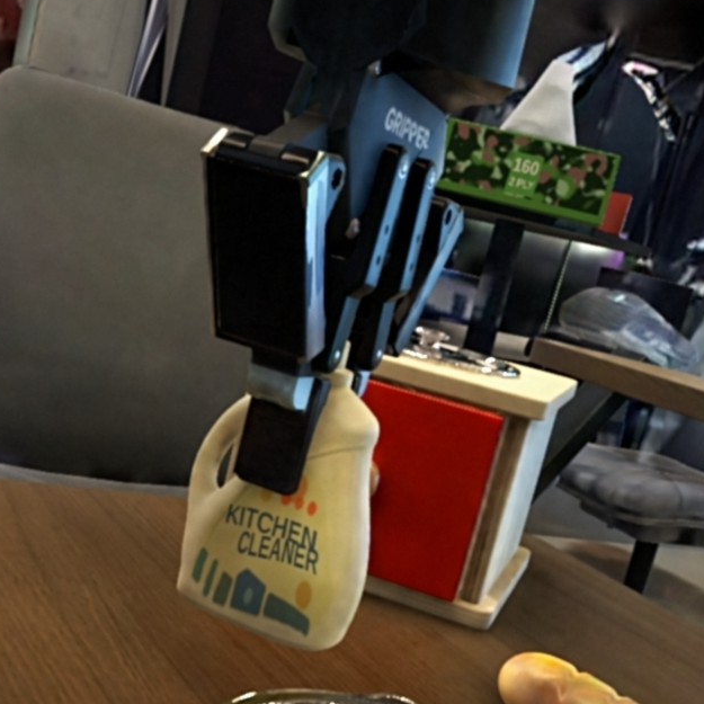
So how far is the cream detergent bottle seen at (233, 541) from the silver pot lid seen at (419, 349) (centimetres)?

roughly 24.0 cm

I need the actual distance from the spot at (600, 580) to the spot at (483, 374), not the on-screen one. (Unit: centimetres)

roughly 18.8 cm

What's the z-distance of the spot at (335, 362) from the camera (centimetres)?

roughly 32.8 cm

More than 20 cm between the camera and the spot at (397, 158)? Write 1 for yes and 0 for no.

1

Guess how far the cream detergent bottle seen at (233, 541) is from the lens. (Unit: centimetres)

roughly 34.5 cm

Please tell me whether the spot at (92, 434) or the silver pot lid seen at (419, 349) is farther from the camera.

the spot at (92, 434)

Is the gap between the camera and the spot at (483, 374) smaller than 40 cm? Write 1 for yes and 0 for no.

0

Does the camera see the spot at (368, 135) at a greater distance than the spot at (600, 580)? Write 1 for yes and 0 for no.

0

